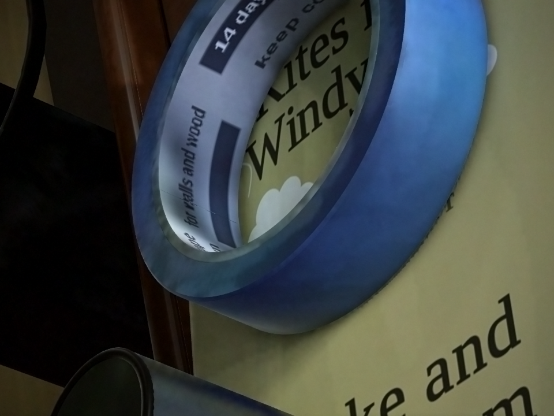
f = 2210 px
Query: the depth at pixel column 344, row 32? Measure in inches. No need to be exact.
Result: 20
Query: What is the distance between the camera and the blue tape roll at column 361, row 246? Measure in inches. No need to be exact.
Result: 18
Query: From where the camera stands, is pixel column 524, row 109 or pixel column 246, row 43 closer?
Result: pixel column 524, row 109
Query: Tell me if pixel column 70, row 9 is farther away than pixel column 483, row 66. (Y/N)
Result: Y
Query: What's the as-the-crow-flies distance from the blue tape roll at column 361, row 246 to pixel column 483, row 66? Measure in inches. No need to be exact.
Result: 2
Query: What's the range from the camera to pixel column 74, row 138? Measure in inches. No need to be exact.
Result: 36
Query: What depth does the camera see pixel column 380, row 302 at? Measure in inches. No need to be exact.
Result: 18
